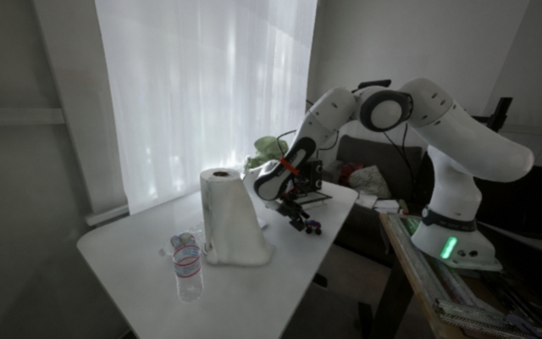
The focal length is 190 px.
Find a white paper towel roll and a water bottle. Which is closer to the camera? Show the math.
White paper towel roll: at (236, 213), depth: about 59.8 cm
Water bottle: at (186, 293), depth: about 48.5 cm
Compare the depths: 48.5 < 59.8
Closer: water bottle
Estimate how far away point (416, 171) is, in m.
1.887
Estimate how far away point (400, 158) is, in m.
1.978
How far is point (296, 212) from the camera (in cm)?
77.9
